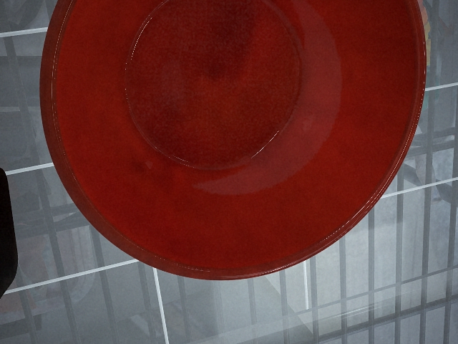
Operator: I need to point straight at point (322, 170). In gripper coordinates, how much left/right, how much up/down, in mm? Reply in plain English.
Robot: To center point (322, 170) on the tool axis, the gripper moves 43 millimeters to the right and 45 millimeters down.
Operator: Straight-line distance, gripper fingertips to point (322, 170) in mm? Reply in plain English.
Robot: The separation between the fingertips and point (322, 170) measures 159 millimeters.
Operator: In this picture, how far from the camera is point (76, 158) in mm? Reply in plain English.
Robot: From the viewpoint of this photo, point (76, 158) is 204 millimeters away.
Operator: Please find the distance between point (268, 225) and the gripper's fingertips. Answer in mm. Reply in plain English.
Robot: Right now, point (268, 225) is 147 millimeters from the gripper tips.
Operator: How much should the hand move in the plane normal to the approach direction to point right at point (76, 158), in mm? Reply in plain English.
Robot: The alignment correction needed for point (76, 158) in the gripper frame is 61 millimeters to the left and 22 millimeters down.
